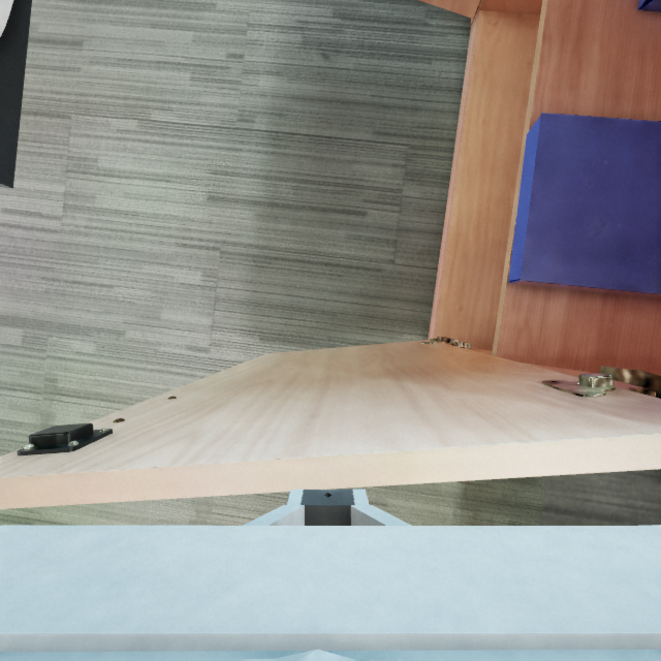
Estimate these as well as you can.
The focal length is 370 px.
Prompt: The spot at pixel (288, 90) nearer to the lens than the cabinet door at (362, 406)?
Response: no

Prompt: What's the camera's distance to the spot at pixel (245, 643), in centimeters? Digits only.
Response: 6.1

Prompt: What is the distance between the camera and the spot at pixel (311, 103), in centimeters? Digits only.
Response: 105.3

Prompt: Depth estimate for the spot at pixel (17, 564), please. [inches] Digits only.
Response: 3.1

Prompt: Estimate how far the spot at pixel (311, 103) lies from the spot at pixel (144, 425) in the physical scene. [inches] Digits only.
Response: 41.0

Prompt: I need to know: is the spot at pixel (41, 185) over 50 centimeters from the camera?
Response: yes

